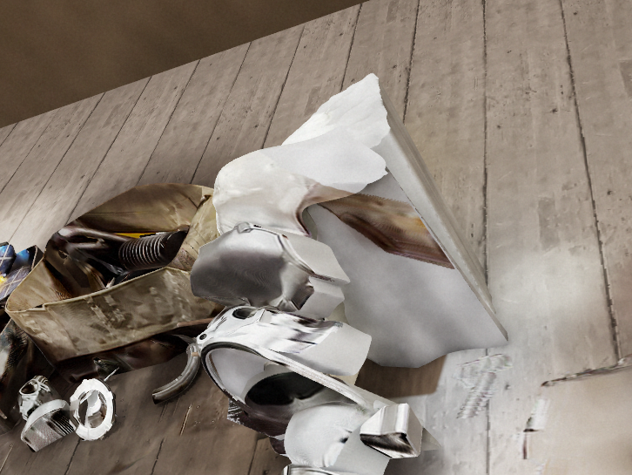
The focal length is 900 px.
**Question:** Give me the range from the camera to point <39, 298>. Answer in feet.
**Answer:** around 5.4 feet

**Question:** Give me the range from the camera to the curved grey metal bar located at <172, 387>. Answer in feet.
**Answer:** around 4.8 feet

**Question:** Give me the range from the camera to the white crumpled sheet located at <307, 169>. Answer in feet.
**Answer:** around 3.7 feet

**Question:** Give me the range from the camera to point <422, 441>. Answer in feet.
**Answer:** around 3.6 feet

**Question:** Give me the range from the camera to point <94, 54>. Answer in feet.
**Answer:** around 9.1 feet

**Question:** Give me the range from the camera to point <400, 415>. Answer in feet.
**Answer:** around 3.5 feet

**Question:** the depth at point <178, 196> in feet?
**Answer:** around 5.5 feet

